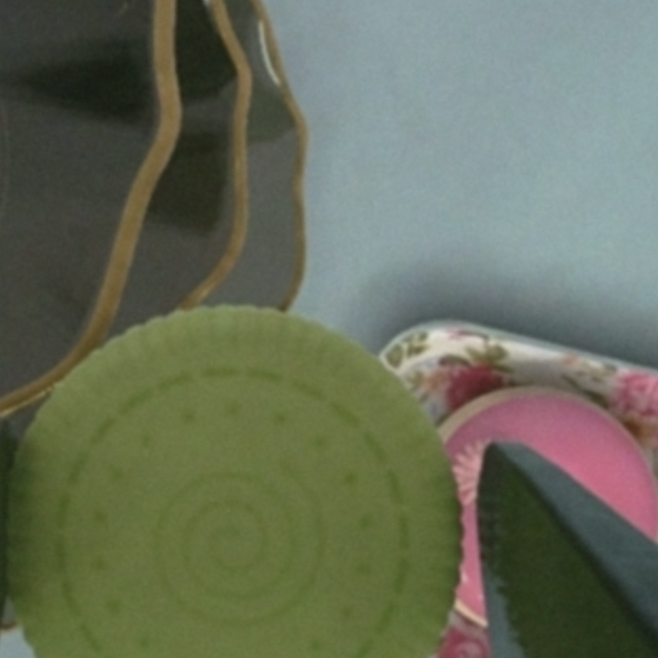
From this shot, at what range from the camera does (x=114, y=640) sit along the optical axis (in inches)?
5.71

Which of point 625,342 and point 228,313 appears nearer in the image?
point 228,313

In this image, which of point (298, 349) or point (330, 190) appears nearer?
point (298, 349)

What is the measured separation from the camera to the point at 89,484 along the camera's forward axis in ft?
0.470

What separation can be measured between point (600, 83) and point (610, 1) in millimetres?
26

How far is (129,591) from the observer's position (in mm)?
145

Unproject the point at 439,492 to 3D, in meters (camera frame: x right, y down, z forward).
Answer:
(0.011, 0.016, 0.146)

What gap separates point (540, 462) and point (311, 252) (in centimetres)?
30.0

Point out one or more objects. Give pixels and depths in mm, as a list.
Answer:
- green round cookie (214,517): 144 mm

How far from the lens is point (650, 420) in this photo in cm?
43.8

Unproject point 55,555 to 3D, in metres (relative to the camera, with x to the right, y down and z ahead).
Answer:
(-0.028, 0.023, 0.144)

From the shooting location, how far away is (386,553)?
146 mm

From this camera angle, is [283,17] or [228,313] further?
[283,17]

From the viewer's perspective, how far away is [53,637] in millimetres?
145

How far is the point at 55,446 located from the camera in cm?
14.3

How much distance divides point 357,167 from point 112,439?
0.299 meters

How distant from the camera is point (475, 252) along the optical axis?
43.8cm
